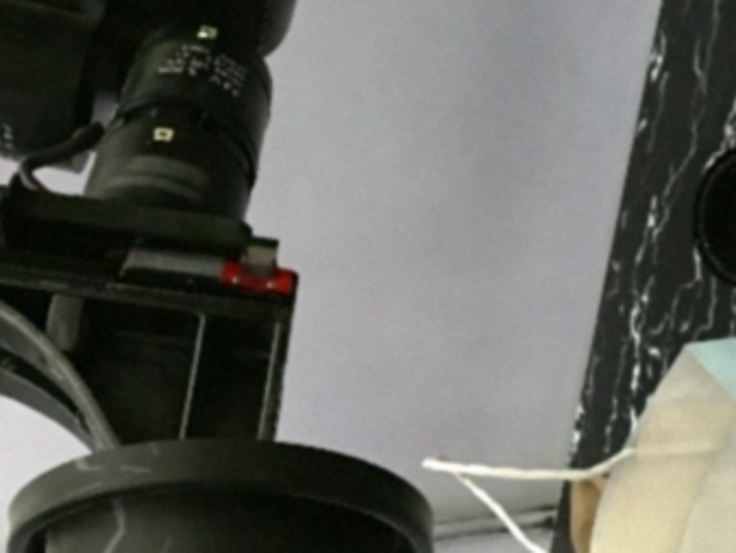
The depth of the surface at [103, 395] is 216 millimeters.
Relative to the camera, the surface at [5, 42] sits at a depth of 271 millimeters.
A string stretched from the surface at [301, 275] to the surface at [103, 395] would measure 618 millimeters.
